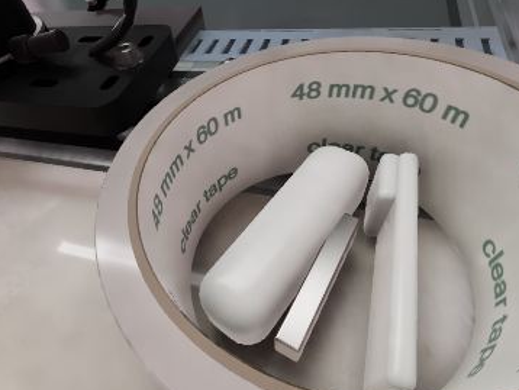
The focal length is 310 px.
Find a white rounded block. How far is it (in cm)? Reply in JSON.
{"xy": [266, 260], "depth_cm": 7.1}
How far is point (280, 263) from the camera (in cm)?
7.0
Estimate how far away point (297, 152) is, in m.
0.106
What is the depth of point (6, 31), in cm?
14.2
